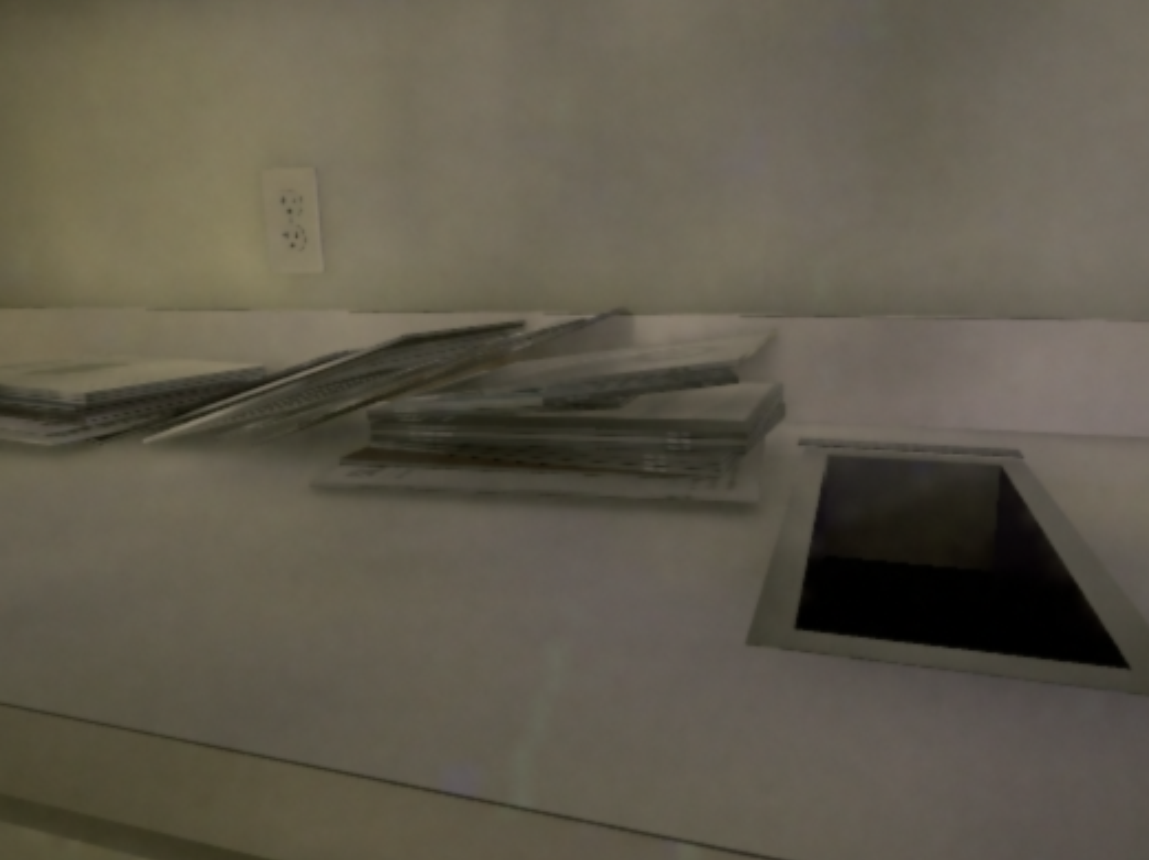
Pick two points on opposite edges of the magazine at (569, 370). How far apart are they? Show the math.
True size ~ 28.4 cm
Edges: (432, 388), (762, 347)
Size in pixels = sqrt((762 - 432)**2 + (388 - 347)**2) = 333 px
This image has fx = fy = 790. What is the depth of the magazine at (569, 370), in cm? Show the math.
Depth = focal length * true size / size in pixels = 790 * 28.4 / 333 = 67.4 cm
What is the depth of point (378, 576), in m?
0.403
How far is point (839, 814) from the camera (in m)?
0.229
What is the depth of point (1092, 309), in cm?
69.7
